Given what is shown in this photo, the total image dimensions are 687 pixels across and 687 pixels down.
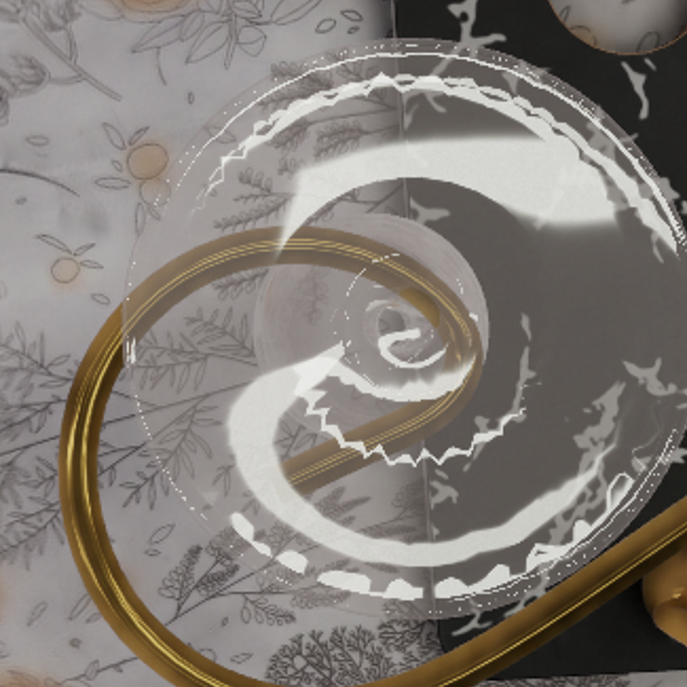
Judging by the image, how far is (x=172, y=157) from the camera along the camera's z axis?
0.43 meters

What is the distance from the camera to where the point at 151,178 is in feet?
1.41

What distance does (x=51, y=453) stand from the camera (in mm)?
433

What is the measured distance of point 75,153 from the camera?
1.409 ft

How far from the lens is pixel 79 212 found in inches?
16.93

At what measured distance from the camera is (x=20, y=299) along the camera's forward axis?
43.1 cm

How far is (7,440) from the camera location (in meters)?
0.43

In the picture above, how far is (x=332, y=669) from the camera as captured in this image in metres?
0.43

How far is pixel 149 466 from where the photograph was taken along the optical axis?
0.43 m
